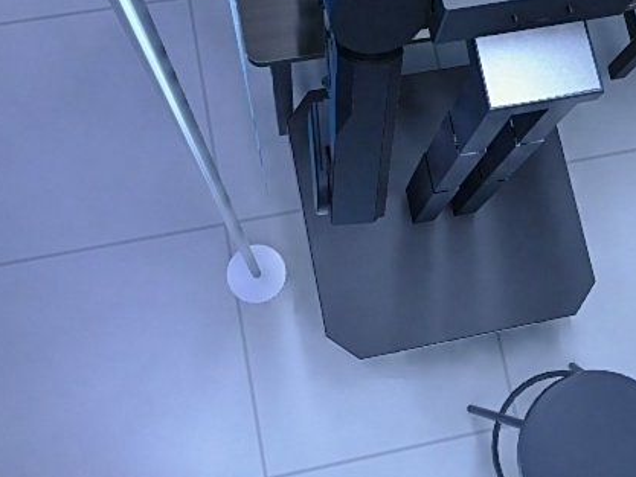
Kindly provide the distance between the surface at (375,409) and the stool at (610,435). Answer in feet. 2.1 ft.
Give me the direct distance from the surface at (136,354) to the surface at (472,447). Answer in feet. 2.7 ft.
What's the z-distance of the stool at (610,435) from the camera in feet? 5.9 ft.
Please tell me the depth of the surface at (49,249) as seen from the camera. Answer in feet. 7.5 ft.
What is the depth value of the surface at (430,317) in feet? 6.7 ft.
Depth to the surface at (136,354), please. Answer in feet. 7.4 ft.
